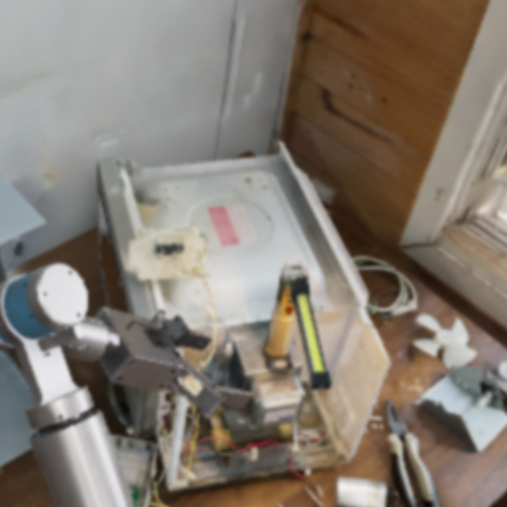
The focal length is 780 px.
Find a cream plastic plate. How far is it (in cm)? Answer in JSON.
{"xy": [172, 244], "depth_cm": 112.6}
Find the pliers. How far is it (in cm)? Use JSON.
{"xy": [396, 426], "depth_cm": 132.2}
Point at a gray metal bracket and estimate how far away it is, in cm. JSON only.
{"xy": [466, 408], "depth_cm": 136.5}
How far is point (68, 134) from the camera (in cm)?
145.6
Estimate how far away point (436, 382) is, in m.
1.41
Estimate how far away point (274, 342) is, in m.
1.08
